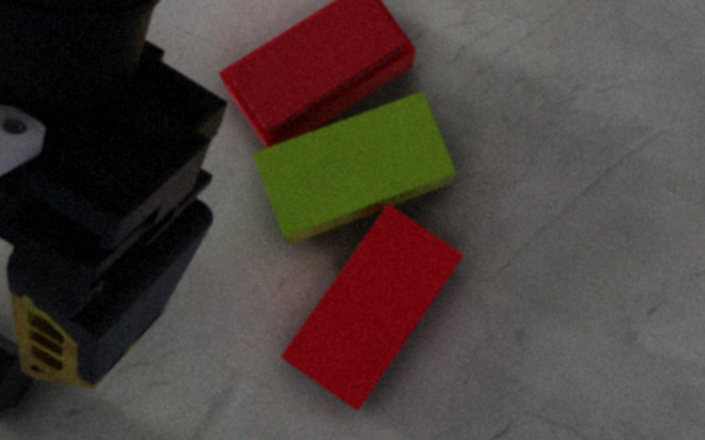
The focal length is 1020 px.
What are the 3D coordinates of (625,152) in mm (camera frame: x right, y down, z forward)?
(103, -26, 380)

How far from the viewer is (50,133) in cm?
23.6

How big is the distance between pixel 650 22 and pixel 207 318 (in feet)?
0.663

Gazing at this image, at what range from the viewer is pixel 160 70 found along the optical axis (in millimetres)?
269

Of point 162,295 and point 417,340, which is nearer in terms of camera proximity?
point 162,295

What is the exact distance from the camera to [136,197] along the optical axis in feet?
0.778

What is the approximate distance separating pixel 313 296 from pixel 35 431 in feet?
0.352

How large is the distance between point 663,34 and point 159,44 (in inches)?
7.59

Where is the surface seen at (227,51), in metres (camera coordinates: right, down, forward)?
(-0.047, -0.063, 0.387)

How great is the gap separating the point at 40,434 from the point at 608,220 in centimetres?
21.8

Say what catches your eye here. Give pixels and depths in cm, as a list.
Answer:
- red toy brick (364, 287): 34.8 cm

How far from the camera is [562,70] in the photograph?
0.385 meters

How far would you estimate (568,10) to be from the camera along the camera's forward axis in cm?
38.9

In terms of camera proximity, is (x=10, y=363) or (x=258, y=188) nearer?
(x=10, y=363)

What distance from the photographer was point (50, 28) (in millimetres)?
218

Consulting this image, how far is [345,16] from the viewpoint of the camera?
1.193 feet

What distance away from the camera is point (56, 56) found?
22.3cm

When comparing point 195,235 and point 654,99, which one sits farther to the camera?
point 654,99
